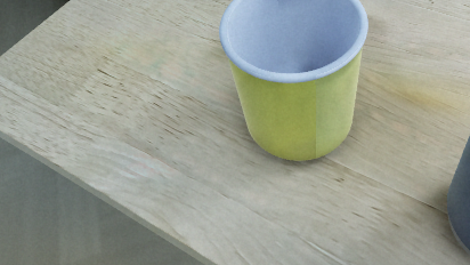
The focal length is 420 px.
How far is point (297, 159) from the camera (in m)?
0.257
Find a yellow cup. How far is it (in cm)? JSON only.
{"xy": [272, 43], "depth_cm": 26.7}
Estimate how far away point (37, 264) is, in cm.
93.8
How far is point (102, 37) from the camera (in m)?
0.337
